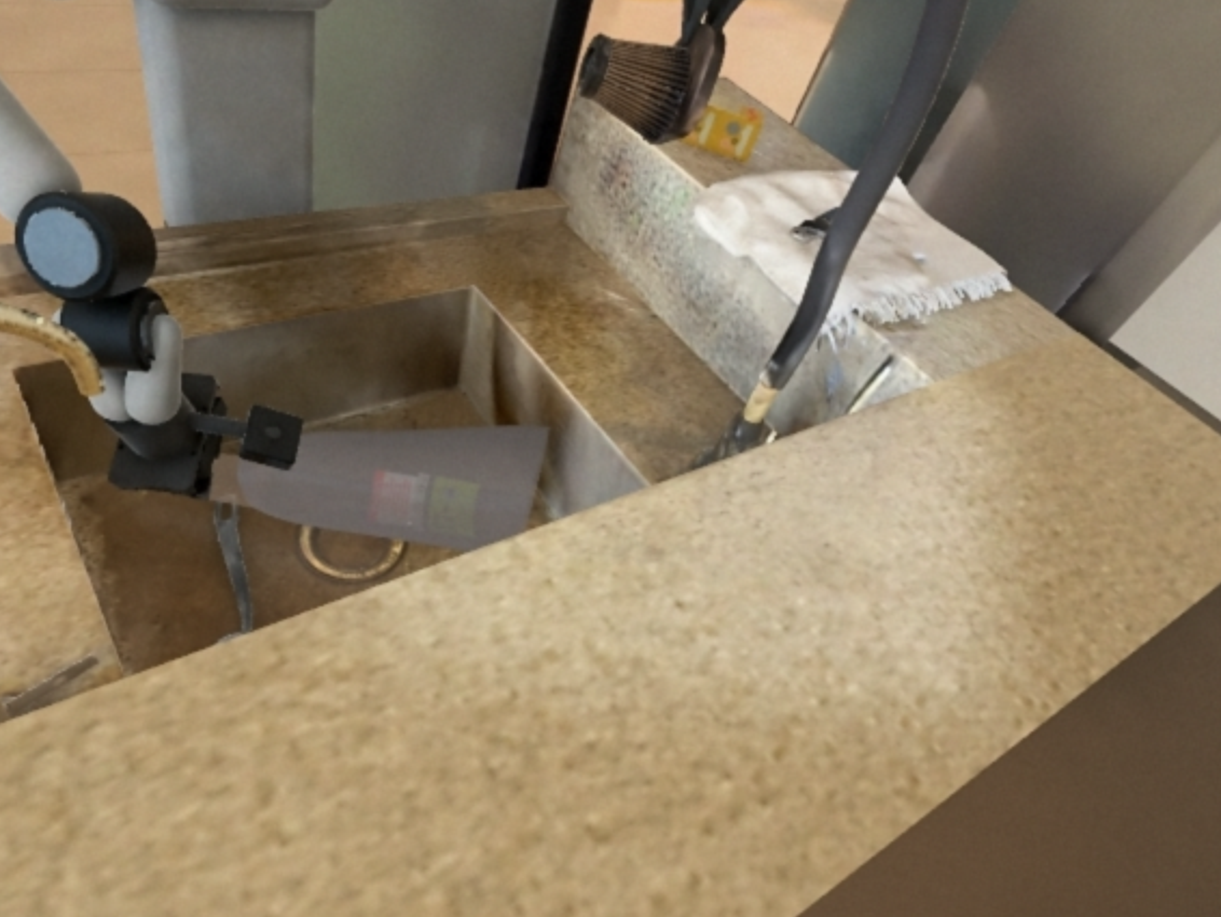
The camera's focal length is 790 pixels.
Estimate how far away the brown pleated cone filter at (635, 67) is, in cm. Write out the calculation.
Real span ≈ 10.8 cm
Edges: (587, 49), (711, 96)
Span in pixels = √((711 - 587)² + (96 - 49)²) = 133 px
Distance from the camera = focal length · real span / span in pixels = 790 · 10.8 / 133 = 64.2 cm
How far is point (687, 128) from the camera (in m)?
0.630
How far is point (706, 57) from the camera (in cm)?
60.6
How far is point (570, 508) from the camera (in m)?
0.816
